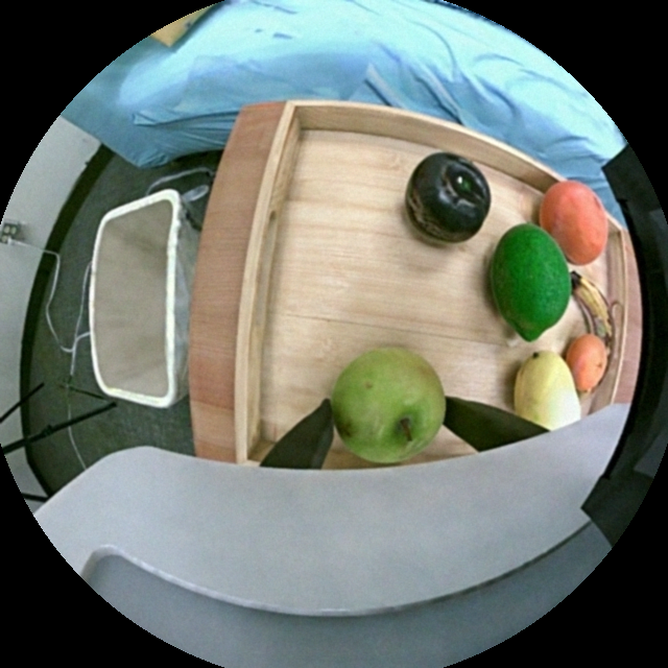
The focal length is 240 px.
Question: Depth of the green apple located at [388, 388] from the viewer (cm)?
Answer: about 11.2 cm

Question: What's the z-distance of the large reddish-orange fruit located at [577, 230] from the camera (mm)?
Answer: about 109 mm

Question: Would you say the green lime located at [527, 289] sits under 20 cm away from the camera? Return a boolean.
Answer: true

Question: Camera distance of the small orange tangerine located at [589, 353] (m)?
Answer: about 0.137 m

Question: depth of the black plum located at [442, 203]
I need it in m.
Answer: about 0.114 m

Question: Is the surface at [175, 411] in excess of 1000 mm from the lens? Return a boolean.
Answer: false

